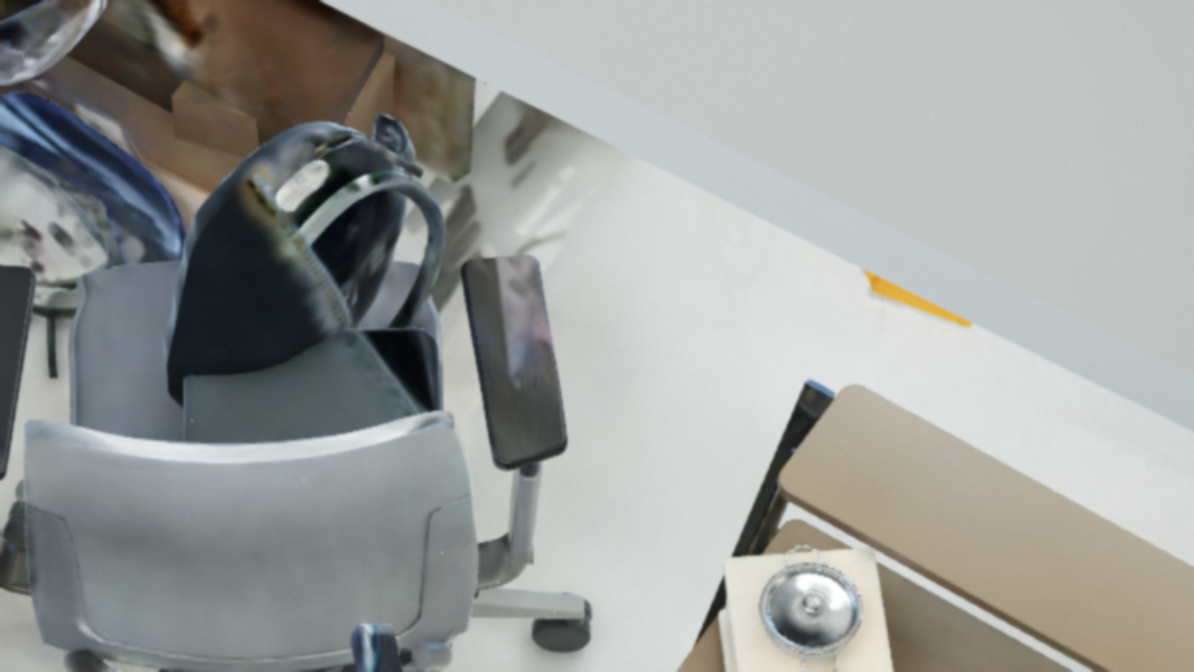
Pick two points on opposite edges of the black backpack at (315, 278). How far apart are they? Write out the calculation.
True span ≈ 28.2 cm
Endpoints: (174, 293), (441, 266)
Span in pixels = √((441 - 174)² + (293 - 266)²) = 268 px
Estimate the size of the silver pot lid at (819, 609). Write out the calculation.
True span ≈ 9.8 cm
Endpoints: (758, 609), (860, 609)
Span in pixels = 860 - 758 = 102 px
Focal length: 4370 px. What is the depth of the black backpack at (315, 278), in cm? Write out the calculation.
Depth = focal length × true span / span in pixels = 4370 × 28.2 / 268 = 459.8 cm
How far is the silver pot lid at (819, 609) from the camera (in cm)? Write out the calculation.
Depth = focal length × true span / span in pixels = 4370 × 9.8 / 102 = 419.9 cm
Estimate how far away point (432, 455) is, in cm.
425.5
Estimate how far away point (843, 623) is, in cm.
417.8
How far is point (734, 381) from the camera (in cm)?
533.7
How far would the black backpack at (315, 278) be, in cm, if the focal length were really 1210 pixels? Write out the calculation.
Depth = focal length × true span / span in pixels = 1210 × 28.2 / 268 = 127.3 cm
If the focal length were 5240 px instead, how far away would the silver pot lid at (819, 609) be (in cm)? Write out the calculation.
Depth = focal length × true span / span in pixels = 5240 × 9.8 / 102 = 503.5 cm
